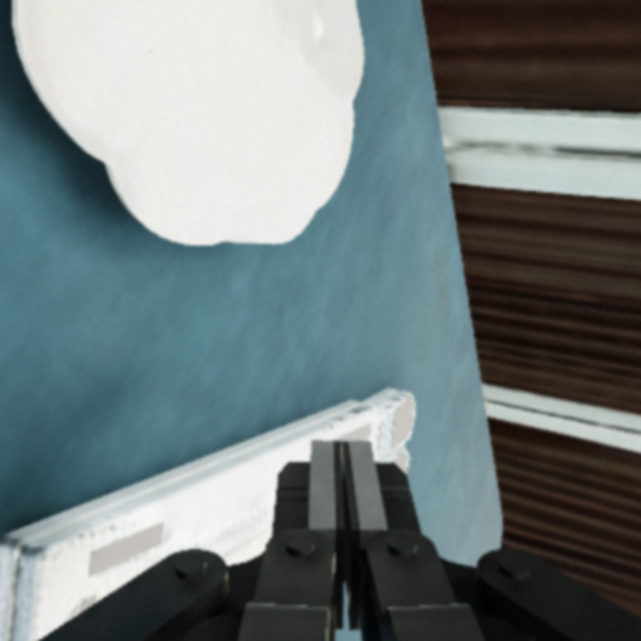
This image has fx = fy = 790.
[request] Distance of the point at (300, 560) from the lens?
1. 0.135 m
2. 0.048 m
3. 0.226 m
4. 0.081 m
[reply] 1
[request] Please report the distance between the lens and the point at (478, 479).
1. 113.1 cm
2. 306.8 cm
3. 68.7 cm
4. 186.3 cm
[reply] 3
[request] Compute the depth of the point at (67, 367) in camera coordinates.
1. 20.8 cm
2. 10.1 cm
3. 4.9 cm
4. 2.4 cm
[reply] 1
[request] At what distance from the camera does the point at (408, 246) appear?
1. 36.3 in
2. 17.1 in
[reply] 2
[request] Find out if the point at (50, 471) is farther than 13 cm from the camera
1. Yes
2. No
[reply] 1
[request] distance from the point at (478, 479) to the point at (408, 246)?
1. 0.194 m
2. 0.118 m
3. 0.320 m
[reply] 3
